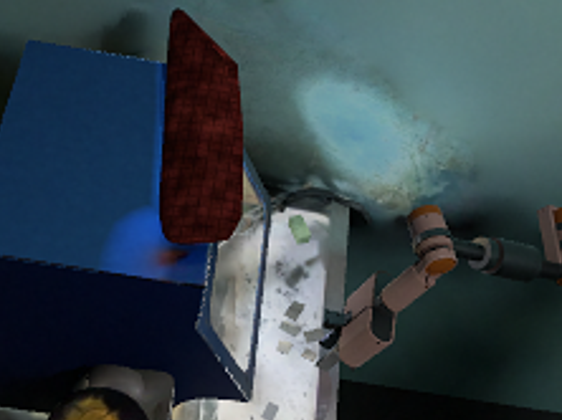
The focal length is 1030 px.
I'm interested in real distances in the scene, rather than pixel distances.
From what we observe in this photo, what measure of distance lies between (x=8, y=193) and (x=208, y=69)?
1.127 ft

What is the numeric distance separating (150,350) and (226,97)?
374 millimetres

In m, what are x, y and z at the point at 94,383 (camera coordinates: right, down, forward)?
(-0.264, 0.246, 1.440)

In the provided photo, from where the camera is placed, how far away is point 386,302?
1.577 metres

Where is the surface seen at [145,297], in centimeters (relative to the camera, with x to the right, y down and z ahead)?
(-17.7, 11.4, 133.3)

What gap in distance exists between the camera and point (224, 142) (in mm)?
1417

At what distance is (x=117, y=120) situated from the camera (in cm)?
144.8

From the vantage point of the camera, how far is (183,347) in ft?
4.689

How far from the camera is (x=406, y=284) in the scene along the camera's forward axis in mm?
1546

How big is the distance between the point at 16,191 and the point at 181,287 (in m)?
0.256

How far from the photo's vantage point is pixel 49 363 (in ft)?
4.935

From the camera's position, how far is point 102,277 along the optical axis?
51.33 inches

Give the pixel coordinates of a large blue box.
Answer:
(94, 292)

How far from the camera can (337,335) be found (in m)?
1.702

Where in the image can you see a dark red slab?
[198, 64]
